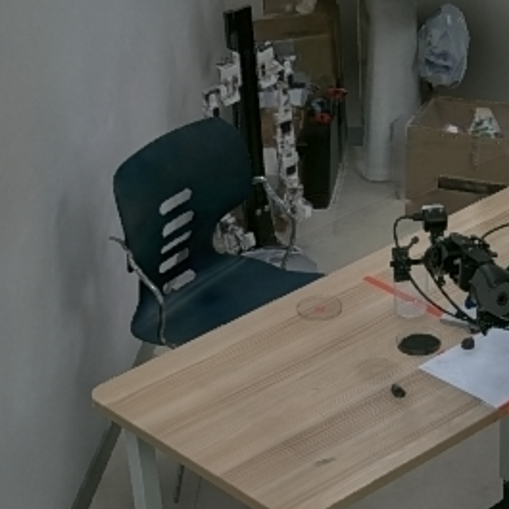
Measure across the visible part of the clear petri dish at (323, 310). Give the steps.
Physical size ≈ 9.1 cm
Edge pixels: (296, 307), (341, 307)
Size in pixels = 341 - 296 = 45 px
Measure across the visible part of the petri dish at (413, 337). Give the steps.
Physical size ≈ 8.8 cm
Edge pixels: (396, 341), (441, 341)
Size in pixels = 441 - 396 = 45 px
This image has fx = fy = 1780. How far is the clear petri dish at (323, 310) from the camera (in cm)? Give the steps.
Depth = focal length × physical size / size in pixels = 1780 × 9.1 / 45 = 360.0 cm
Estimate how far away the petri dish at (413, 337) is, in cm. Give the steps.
Depth = focal length × physical size / size in pixels = 1780 × 8.8 / 45 = 348.1 cm
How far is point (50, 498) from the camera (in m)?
4.028
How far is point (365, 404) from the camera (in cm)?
325.5
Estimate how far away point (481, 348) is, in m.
3.397
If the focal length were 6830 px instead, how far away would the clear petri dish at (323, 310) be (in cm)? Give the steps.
Depth = focal length × physical size / size in pixels = 6830 × 9.1 / 45 = 1381.2 cm
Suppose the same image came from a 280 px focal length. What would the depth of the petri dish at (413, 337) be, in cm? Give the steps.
Depth = focal length × physical size / size in pixels = 280 × 8.8 / 45 = 54.8 cm
